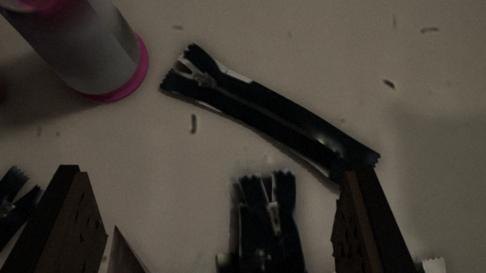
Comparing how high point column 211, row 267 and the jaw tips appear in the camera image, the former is lower.
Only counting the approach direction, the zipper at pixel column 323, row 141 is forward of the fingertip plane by 6.4 inches.
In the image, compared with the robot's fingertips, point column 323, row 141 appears higher.
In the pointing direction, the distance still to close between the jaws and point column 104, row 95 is 7.6 inches.
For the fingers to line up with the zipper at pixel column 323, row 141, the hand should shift 2.4 inches right.
